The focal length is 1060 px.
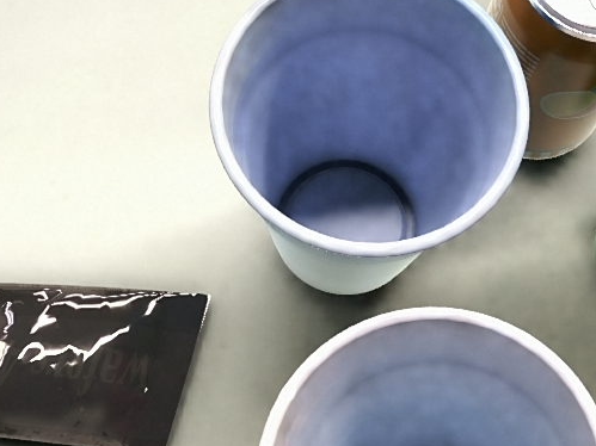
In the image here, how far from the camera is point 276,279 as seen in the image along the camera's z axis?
411 mm

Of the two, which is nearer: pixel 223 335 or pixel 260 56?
pixel 260 56

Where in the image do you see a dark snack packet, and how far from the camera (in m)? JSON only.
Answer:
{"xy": [66, 378], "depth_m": 0.381}

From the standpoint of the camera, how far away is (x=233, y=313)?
1.335ft

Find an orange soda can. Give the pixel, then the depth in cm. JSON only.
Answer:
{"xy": [583, 51], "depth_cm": 33.5}

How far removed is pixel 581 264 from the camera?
41.5 cm

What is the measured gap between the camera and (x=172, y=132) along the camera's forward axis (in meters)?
0.429

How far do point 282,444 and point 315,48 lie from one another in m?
0.132

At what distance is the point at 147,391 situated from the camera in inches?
15.36

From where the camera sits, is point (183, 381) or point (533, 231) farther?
point (533, 231)

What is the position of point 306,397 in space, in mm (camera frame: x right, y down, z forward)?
(2, 48, 292)

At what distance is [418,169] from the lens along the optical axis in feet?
1.314

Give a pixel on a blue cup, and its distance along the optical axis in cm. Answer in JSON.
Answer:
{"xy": [314, 100], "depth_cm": 37.9}

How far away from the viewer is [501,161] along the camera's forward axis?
31.1cm

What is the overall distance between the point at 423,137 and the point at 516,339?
12.0 cm

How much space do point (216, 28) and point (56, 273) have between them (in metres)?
0.121

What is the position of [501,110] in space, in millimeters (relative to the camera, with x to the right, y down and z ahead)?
(62, -34, 321)

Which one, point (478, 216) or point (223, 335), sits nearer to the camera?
point (478, 216)

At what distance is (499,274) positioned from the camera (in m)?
0.414

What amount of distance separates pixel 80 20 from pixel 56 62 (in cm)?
2.1
